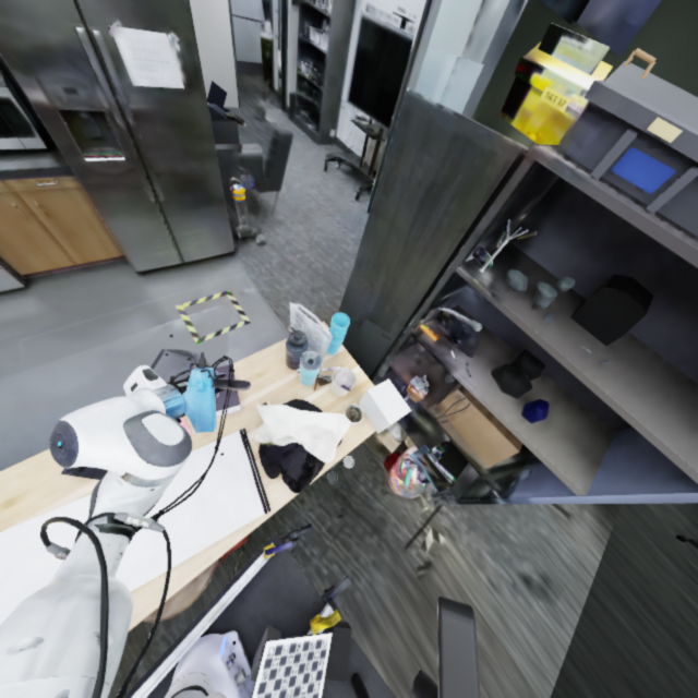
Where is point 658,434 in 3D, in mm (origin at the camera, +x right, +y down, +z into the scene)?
(875, 242, 703)

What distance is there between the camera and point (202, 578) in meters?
0.960

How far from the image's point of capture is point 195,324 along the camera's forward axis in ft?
7.406

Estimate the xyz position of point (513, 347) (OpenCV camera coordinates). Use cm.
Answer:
(88.6, -0.9, 134.2)

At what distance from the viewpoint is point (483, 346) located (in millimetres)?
1316

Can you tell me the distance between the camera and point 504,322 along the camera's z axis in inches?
52.10

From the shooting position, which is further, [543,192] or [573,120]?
[543,192]

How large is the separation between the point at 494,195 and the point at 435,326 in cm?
68.6

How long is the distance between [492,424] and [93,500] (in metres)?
1.376

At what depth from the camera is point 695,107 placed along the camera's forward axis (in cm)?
61.6

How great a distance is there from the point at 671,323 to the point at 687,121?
0.637 metres

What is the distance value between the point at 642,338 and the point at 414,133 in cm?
112.0

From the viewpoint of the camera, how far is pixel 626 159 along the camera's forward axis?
57.5 centimetres

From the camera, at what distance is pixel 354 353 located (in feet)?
5.719

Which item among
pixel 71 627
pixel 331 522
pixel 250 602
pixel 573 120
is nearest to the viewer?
pixel 71 627

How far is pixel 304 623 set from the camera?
2.389 feet

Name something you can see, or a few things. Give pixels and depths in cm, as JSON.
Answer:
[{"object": "white box", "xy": [376, 401], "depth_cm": 98.6}, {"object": "black cloth", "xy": [297, 474], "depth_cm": 85.4}, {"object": "crumpled cream cloth", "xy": [285, 418], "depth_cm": 86.2}]

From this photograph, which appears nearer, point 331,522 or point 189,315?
point 331,522
